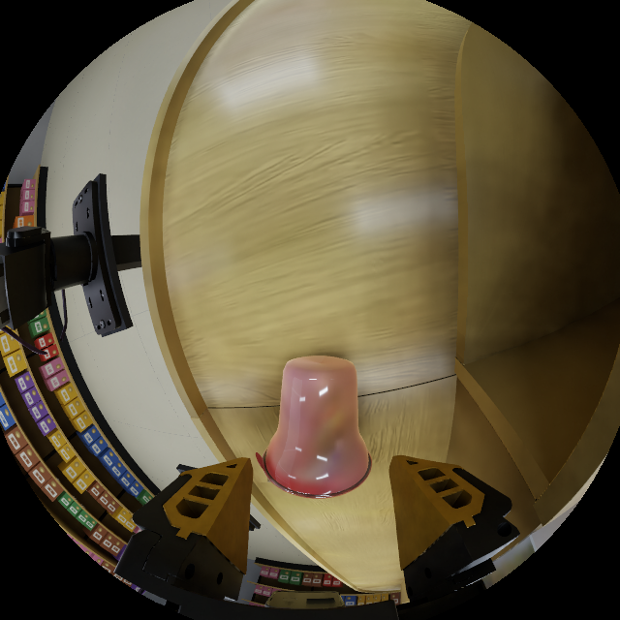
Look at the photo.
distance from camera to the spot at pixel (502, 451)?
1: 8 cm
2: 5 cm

1

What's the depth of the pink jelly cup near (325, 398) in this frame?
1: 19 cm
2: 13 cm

2

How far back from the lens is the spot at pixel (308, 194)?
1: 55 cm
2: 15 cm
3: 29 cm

2

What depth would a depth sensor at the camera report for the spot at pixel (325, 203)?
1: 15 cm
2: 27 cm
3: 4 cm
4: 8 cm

1

